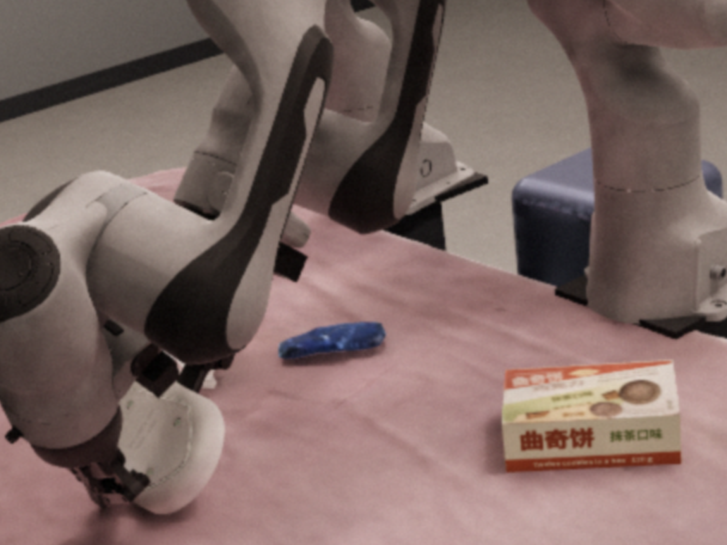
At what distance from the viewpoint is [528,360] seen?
135.8cm

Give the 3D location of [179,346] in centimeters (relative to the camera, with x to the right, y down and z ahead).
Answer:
(-12.8, 5.2, 95.9)

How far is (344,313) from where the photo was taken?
150.9 cm

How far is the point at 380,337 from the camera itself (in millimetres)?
1420

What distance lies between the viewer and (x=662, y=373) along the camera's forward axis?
1.198 meters

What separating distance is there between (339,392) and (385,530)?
0.249 m

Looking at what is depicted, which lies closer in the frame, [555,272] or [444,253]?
[444,253]

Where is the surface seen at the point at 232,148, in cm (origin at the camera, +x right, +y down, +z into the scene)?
(-11.3, -10.7, 118.1)

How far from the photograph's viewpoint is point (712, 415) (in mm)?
1219

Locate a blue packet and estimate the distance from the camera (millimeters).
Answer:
[373, 337], 1417 millimeters

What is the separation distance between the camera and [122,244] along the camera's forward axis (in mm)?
966

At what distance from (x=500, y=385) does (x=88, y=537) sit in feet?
1.351

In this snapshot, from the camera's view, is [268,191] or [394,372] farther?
[394,372]

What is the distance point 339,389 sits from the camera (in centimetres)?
135.1

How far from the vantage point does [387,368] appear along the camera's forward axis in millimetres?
1378

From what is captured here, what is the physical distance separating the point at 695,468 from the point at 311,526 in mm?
325

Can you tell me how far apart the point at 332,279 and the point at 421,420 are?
364mm

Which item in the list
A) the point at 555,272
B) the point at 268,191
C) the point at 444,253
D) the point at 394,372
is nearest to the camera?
the point at 268,191
